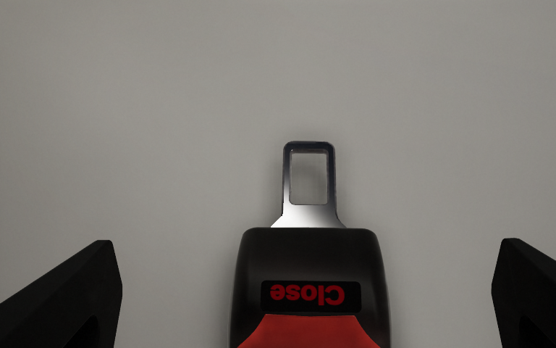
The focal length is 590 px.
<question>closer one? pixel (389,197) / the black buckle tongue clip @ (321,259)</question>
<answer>the black buckle tongue clip @ (321,259)</answer>
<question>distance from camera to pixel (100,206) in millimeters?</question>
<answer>233 millimeters</answer>
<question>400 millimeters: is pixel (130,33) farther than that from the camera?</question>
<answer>no</answer>
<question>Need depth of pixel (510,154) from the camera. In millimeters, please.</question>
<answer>240 millimeters</answer>
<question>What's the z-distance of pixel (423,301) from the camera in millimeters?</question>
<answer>208 millimeters</answer>
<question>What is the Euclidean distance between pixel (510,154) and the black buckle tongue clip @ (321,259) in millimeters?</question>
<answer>103 millimeters</answer>
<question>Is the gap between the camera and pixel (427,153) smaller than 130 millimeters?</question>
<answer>no</answer>
